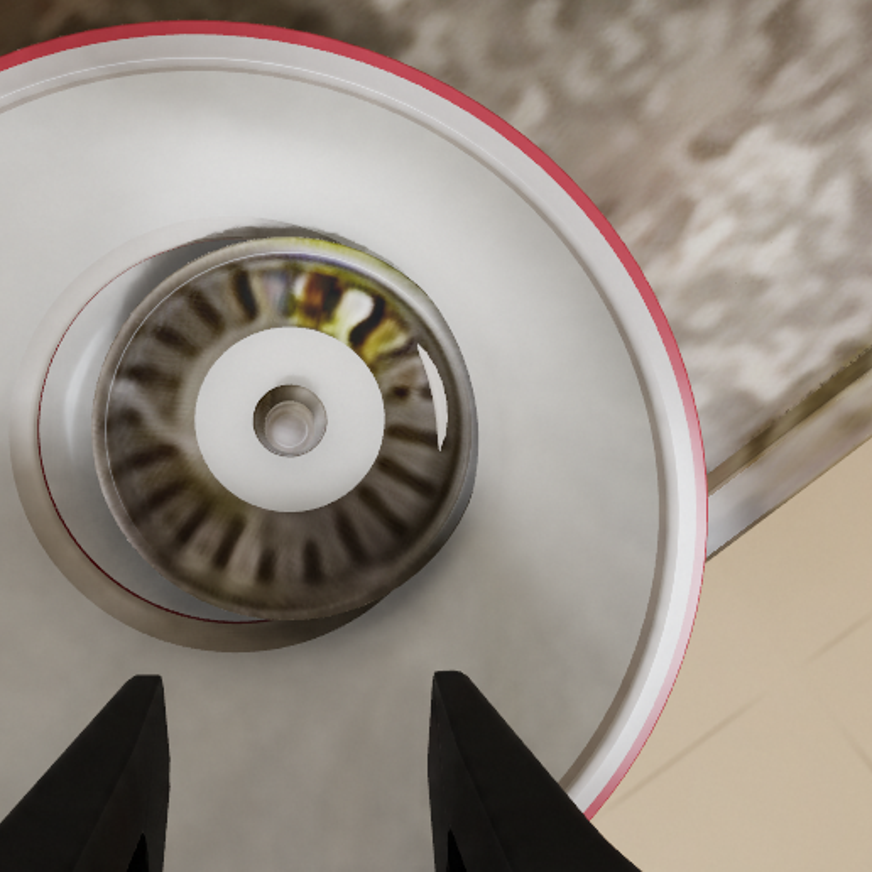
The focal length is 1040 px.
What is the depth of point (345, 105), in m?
0.156
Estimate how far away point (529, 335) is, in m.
0.192
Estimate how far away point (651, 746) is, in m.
1.130
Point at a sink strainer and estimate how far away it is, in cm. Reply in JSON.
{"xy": [146, 360], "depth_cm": 22.3}
